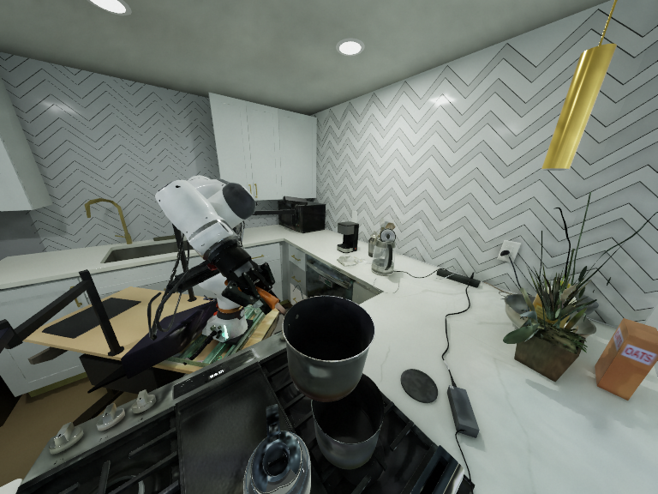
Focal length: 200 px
Given 30 centimeters, is the orange carton @ (628,364) nearer the camera than that?
no
I'd like to know which is nearer the camera: the large saucepan @ (329,336) or the surface at (496,382).
the large saucepan @ (329,336)
please estimate depth for the potted plant @ (532,349)
Give it in cm. No need to be exact.
71 centimeters
Between the surface at (393,438) and the surface at (609,219), which is nearer the lens?
the surface at (393,438)
Quick one: depth of the surface at (220,369) (cm)? No need to be exact.
70 centimeters
How far apart are the orange carton @ (628,364) and the potted plant @ (532,349) in real space, point to point (cm)? No need to be exact.
22 centimeters
Check whether the distance from the camera to the surface at (278,254) exceeds 500 centimeters.
no
Guess how far the surface at (107,466) is from the lens. Give it in cm. No need to be exact.
44 centimeters
